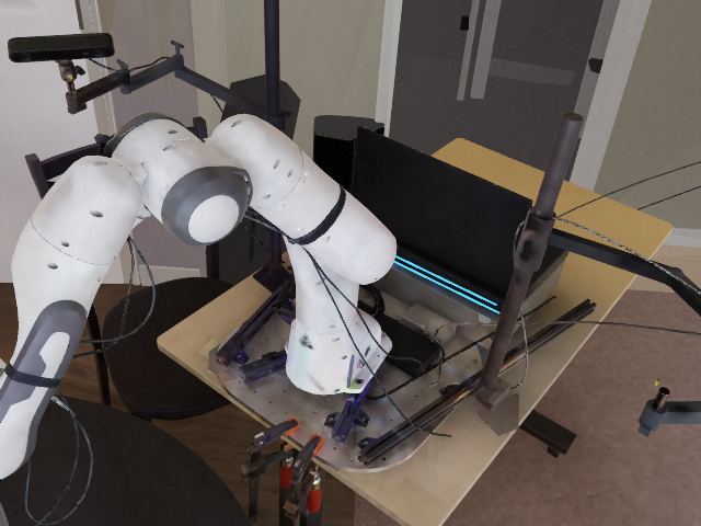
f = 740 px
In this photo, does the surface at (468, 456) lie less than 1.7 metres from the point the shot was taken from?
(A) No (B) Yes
B
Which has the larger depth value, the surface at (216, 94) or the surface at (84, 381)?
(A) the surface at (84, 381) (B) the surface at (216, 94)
A
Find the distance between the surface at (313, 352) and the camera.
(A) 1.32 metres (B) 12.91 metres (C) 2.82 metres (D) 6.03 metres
A
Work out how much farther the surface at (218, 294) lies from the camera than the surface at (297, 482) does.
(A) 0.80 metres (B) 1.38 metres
A
